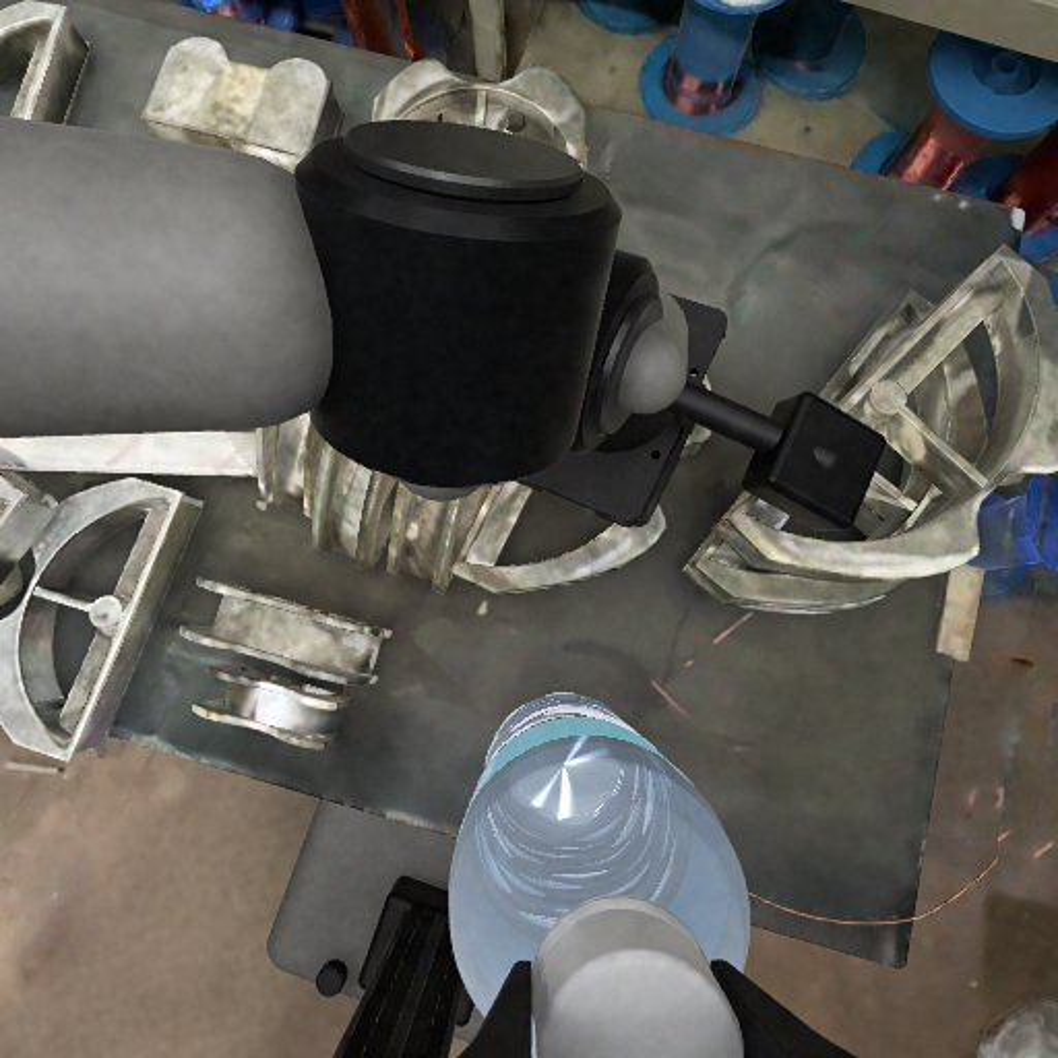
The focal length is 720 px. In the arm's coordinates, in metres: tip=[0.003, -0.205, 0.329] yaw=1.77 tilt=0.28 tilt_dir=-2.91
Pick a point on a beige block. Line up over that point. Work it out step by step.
Beige block: pixel (955, 618)
Spot straight below the gripper: (567, 770)
Gap right in the image ≈ 0.214 m
Gap up in the image ≈ 0.077 m
Image right, in the arm's axes = (cos(yaw), sin(yaw)) = (cos(1.77), sin(1.77)) = (-0.198, 0.980)
Image up, in the arm's axes = (-sin(yaw), cos(yaw)) = (-0.980, -0.198)
Move = gap right × image right + gap up × image up = 0.214 × (-0.198, 0.980) + 0.077 × (-0.980, -0.198) = (-0.118, 0.194) m
Target = tip + move = (0.003, -0.205) + (-0.118, 0.194) = (-0.115, -0.011) m
Length of the move = √((-0.118)² + 0.194²) = 0.227 m
Lined up before moving (within 0.02 m)? 0.227 ≥ 0.02, so no
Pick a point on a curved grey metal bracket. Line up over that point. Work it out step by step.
Curved grey metal bracket: pixel (1003, 288)
Spot straight below the gripper: (567, 770)
Gap right in the image ≈ 0.208 m
Gap up in the image ≈ 0.230 m
Image right, in the arm's axes = (cos(yaw), sin(yaw)) = (cos(1.77), sin(1.77)) = (-0.198, 0.980)
Image up, in the arm's axes = (-sin(yaw), cos(yaw)) = (-0.980, -0.198)
Move = gap right × image right + gap up × image up = 0.208 × (-0.198, 0.980) + 0.230 × (-0.980, -0.198) = (-0.267, 0.158) m
Target = tip + move = (0.003, -0.205) + (-0.267, 0.158) = (-0.264, -0.047) m
Length of the move = √((-0.267)² + 0.158²) = 0.310 m
Lined up before moving (within 0.02 m)? 0.310 ≥ 0.02, so no
